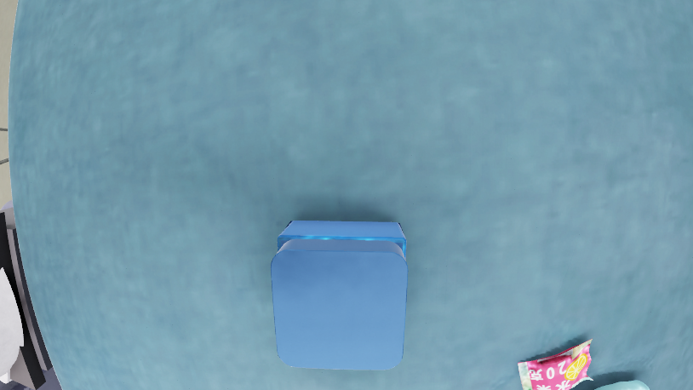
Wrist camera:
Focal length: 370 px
1. If I'm looking through this camera, how far away is the blue block at column 349, row 314, in centimeters?
16.2 cm.
2. If you measured straight from the pink candy packet at column 553, row 382 to the blue block at column 349, row 314 with a ruler, what would you get, in centimeters?
17.0 cm.
3. Give me the width of the blue block at column 349, row 314, please. (Unit: centimeters)
6.0 cm.
4. camera to the pink candy packet at column 553, row 382 distance pls
(Unit: centimeters)
22.3 cm.
